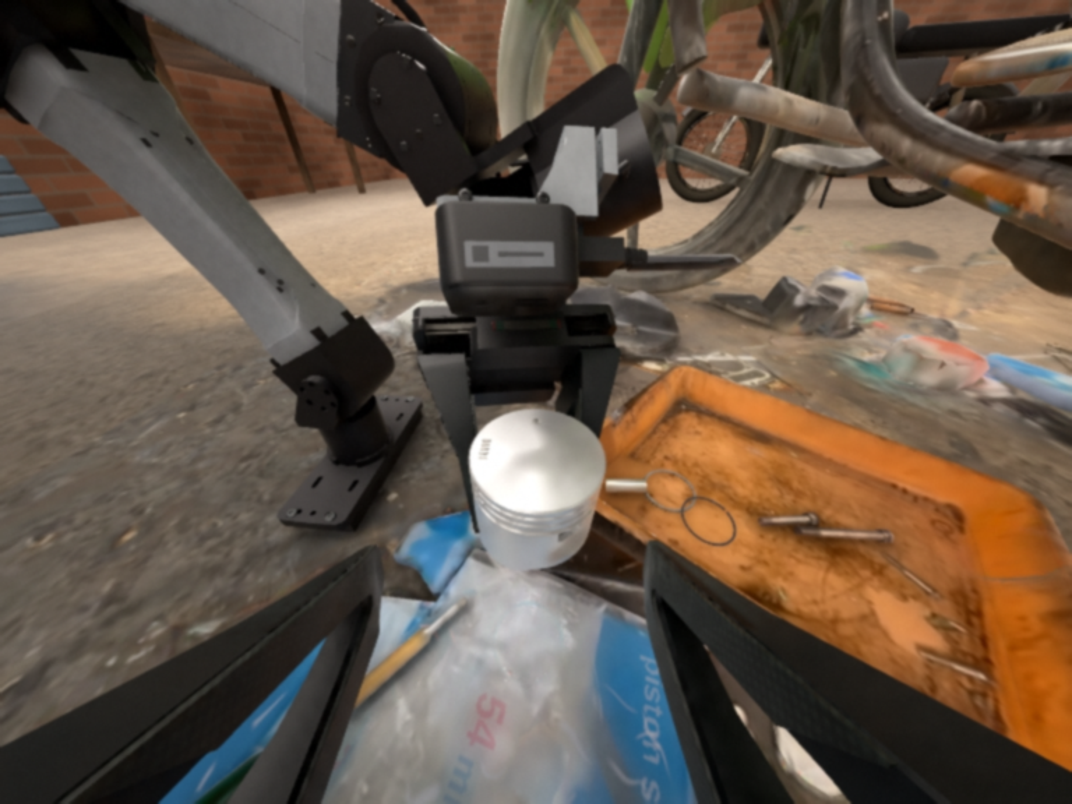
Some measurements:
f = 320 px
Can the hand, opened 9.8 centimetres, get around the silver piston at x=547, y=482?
Yes
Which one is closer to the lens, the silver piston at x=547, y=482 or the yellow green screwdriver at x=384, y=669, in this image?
It looks like the silver piston is nearer.
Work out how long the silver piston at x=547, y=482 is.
Roughly 6.6 centimetres at its longest.
